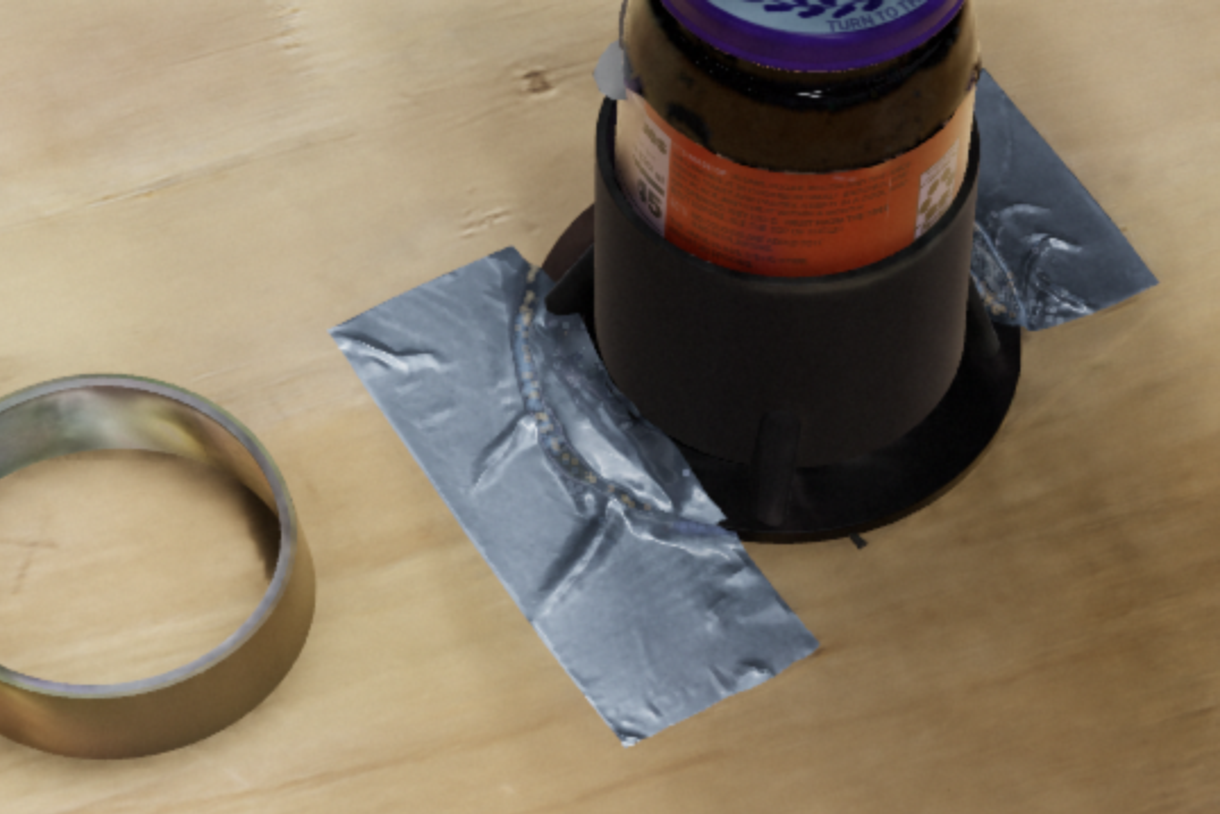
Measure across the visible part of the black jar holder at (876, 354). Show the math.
Actual span ≈ 10.1 cm
Edge pixels: (553, 314), (1020, 334)
Apparent span = √((1020 − 553)² + (334 − 314)²) = 467 px
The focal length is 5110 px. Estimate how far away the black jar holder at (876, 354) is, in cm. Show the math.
Depth = focal length × actual span ÷ apparent span = 5110 × 10.1 ÷ 467 = 110.5 cm
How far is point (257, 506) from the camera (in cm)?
107.4
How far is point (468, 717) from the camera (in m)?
1.04
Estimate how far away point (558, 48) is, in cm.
115.2
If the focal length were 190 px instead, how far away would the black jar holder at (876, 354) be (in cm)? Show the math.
Depth = focal length × actual span ÷ apparent span = 190 × 10.1 ÷ 467 = 4.1 cm
